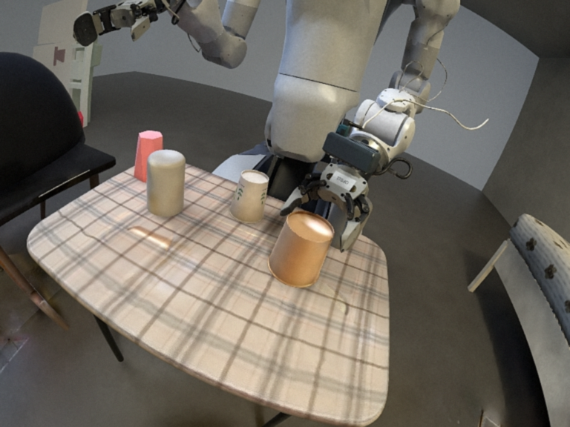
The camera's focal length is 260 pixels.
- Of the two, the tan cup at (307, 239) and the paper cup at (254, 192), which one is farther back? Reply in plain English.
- The more distant is the paper cup.
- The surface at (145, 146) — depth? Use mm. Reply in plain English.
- It's 472mm away.
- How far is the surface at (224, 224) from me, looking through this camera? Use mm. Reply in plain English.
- Approximately 473mm.
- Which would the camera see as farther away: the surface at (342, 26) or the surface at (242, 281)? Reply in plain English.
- Farther: the surface at (342, 26)
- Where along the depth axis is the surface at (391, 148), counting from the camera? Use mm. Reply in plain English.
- Around 397mm.
